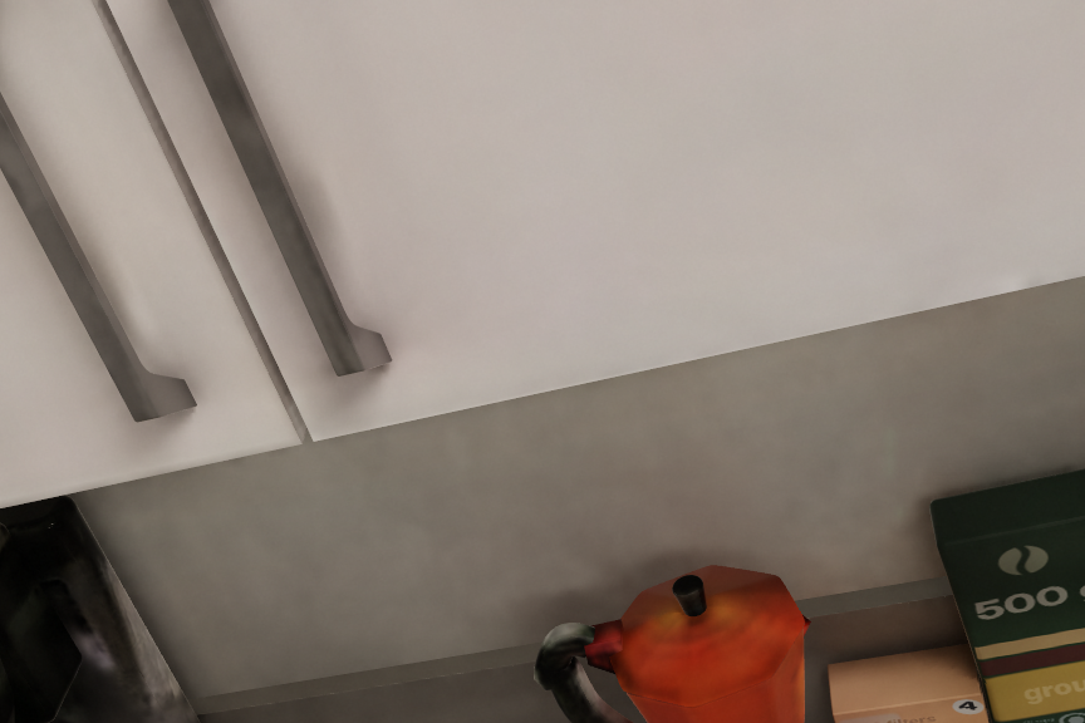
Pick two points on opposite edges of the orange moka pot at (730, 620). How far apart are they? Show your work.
Real span ≈ 14.4 cm
Edges: (541, 643), (803, 643)
Apparent span = 803 - 541 = 262 px
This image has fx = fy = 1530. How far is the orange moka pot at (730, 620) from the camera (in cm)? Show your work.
Distance = focal length * real span / apparent span = 1530 * 14.4 / 262 = 84.1 cm
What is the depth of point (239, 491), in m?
1.030
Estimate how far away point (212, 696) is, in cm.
114.0
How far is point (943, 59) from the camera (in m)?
0.480
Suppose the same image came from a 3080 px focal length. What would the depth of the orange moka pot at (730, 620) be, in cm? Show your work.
Distance = focal length * real span / apparent span = 3080 * 14.4 / 262 = 169.3 cm
